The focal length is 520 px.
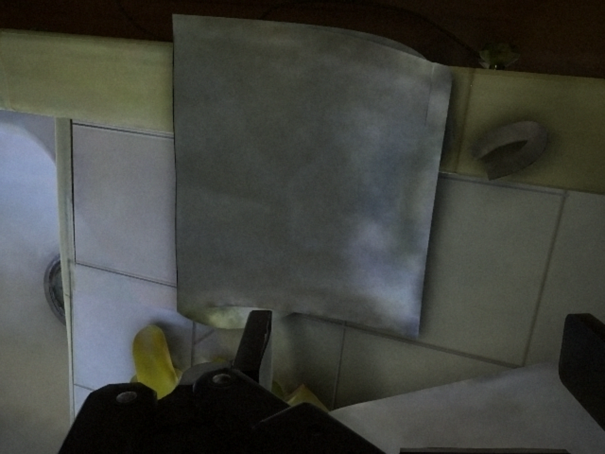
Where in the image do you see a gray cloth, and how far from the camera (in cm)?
[314,205], 30.7 cm

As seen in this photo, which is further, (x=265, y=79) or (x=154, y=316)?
(x=154, y=316)

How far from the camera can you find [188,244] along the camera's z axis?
34.8cm

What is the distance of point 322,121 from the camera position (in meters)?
0.290

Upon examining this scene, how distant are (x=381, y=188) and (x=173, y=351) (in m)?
0.206

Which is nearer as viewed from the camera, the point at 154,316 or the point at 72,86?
the point at 72,86

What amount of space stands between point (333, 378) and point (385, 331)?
52 mm

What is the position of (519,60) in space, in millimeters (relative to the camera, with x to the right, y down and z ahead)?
(451, -347, 1085)

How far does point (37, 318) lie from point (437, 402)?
581 mm

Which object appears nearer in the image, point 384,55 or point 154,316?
point 384,55

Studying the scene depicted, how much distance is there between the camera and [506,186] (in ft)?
0.946

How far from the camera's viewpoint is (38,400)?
71.6 centimetres

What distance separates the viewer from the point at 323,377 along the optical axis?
0.355 m

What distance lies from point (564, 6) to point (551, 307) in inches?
37.91

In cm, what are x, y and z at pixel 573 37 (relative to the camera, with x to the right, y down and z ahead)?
(54.2, -37.9, 104.4)

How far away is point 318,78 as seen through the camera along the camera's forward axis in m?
0.282

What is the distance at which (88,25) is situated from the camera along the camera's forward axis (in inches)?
54.94

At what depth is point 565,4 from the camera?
1.035 m
